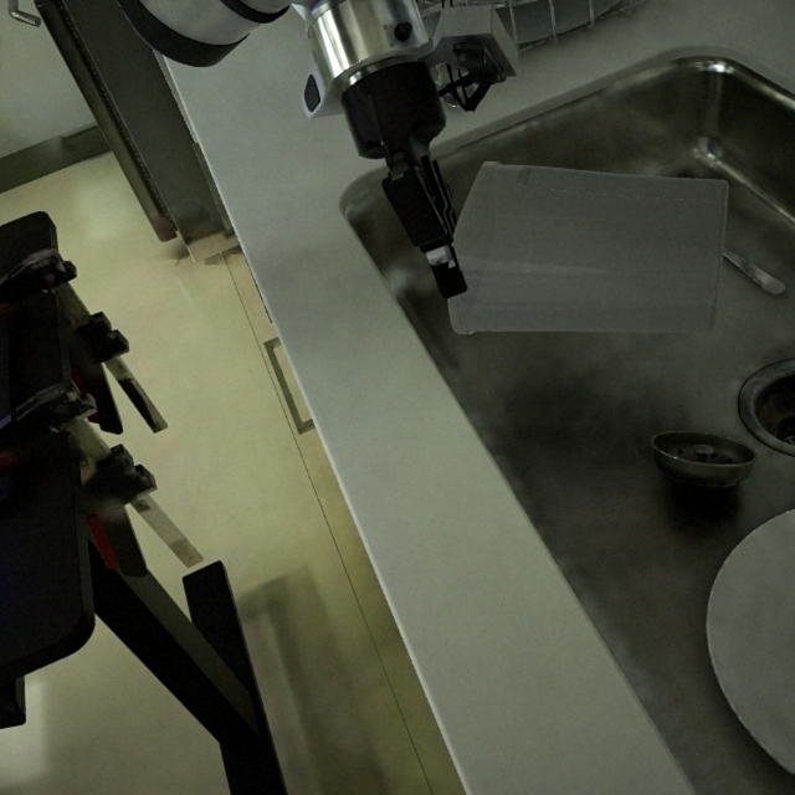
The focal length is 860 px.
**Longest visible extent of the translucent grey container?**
approximately 0.201 m

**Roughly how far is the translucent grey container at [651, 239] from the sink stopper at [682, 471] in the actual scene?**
approximately 0.176 m

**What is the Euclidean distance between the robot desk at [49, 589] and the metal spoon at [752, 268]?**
approximately 0.679 m

